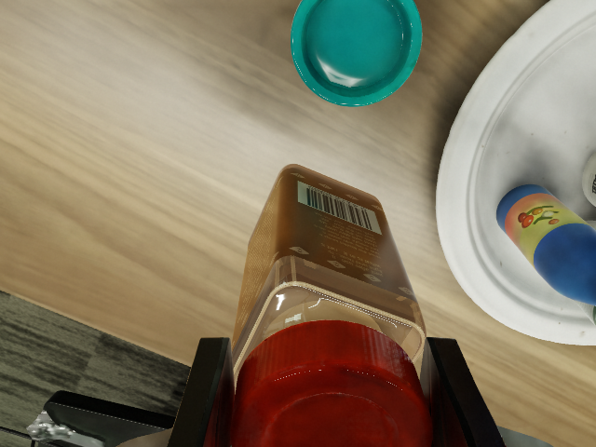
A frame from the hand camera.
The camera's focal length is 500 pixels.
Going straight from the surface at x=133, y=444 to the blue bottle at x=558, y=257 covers 8 inches.
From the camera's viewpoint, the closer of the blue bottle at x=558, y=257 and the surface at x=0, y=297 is the blue bottle at x=558, y=257.
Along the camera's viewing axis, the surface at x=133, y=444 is 4 inches out.
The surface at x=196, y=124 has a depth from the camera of 10 inches.
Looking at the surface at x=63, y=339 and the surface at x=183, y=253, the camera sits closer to the surface at x=183, y=253.
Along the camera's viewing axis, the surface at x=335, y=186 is 7 inches out.
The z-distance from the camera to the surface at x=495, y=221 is 11 inches.
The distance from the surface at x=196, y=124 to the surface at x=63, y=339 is 64 inches.
